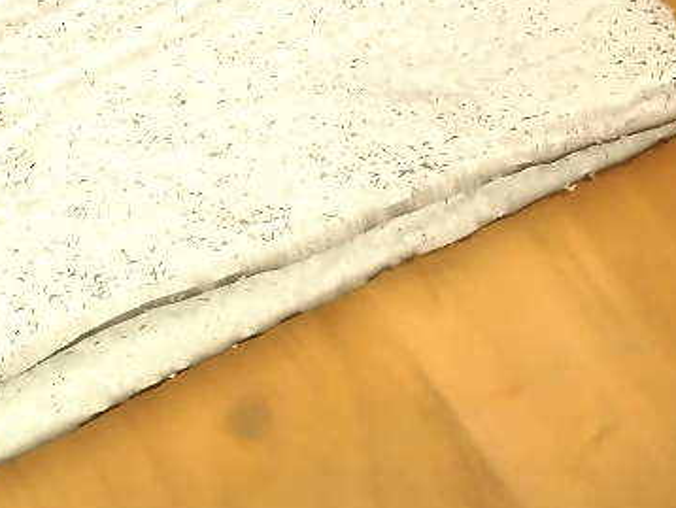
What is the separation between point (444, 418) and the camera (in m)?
0.230

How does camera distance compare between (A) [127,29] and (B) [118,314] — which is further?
(A) [127,29]

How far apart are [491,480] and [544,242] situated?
0.047 meters

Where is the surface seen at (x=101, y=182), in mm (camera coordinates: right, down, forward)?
(-45, -14, 237)

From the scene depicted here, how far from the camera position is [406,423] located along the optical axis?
23.0 cm

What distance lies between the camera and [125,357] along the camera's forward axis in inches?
8.96

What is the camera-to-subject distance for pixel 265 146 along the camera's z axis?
239 mm

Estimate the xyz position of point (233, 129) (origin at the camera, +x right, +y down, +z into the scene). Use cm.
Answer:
(-2.0, -2.4, 24.1)

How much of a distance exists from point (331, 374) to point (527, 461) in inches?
1.53

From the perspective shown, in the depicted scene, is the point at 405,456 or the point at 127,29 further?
the point at 127,29

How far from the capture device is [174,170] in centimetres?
23.8

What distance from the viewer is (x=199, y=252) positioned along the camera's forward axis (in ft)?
0.754

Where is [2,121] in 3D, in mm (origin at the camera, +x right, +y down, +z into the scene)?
(-65, -26, 242)

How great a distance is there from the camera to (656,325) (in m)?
0.237

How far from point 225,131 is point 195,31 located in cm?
2.3

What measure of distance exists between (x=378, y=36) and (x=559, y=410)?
78mm

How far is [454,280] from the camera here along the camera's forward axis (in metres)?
0.240

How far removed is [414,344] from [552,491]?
0.037 metres

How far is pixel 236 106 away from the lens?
0.242 meters
